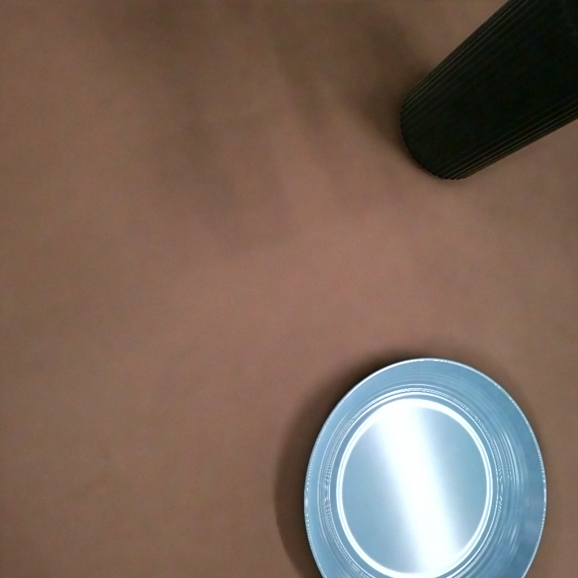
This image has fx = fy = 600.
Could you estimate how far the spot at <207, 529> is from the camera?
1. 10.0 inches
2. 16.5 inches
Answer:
2.
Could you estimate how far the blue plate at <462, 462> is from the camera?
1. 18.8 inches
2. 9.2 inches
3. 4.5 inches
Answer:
1.
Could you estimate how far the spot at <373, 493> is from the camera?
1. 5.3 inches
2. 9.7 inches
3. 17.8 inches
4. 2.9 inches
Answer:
3.
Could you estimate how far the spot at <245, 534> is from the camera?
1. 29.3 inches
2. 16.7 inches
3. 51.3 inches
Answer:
2.
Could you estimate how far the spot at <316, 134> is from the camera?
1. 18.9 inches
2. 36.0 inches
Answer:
1.
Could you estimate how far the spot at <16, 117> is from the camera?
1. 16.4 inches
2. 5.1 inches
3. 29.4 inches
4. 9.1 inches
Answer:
1.
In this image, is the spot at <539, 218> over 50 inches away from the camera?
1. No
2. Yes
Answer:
1.
